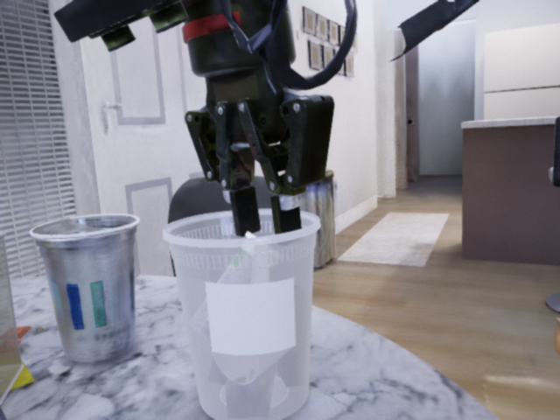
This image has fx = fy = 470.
Pick the farther one: point (185, 133) or the metal cup at (87, 325). Use a full sentence.
Of point (185, 133) and the metal cup at (87, 325), the one sitting further away is point (185, 133).
How far are the metal cup at (87, 325) and the yellow paper at (26, 379) from each other, in millimetres? Use a full sentence.
A string stretched from the metal cup at (87, 325) to the yellow paper at (26, 379) would measure 65 mm.
Find the depth of the yellow paper at (26, 379). Measure in millimetres. Use a full sentence.
Measured from the camera, the yellow paper at (26, 379) is 415 mm away.
Distance of point (146, 45) from camera < 1400 mm?
No
